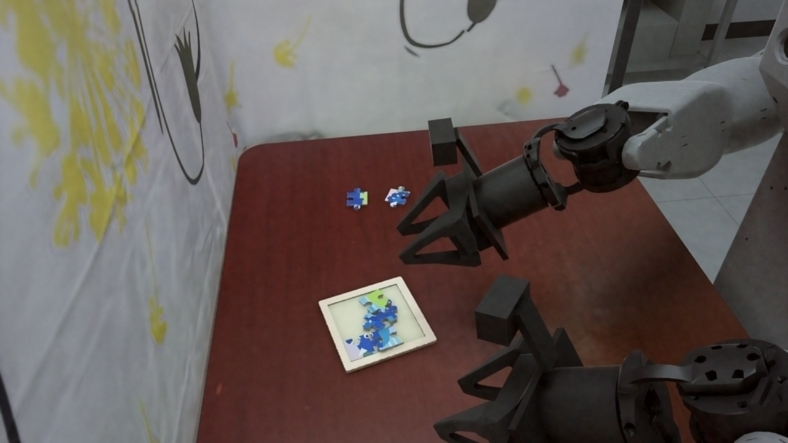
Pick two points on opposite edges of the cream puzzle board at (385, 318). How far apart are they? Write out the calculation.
Real span: about 10.8 cm
Endpoints: (331, 337), (419, 307)
Span in pixels = sqrt((419 - 331)^2 + (337 - 307)^2) = 93 px
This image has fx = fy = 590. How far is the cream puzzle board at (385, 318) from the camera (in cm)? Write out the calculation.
Depth = focal length * real span / span in pixels = 590 * 10.8 / 93 = 68.5 cm
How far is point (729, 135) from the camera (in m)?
0.617
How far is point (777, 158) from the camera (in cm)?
64.3
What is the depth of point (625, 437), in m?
0.366
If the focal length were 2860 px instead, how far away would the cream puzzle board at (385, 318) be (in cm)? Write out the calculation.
Depth = focal length * real span / span in pixels = 2860 * 10.8 / 93 = 332.1 cm
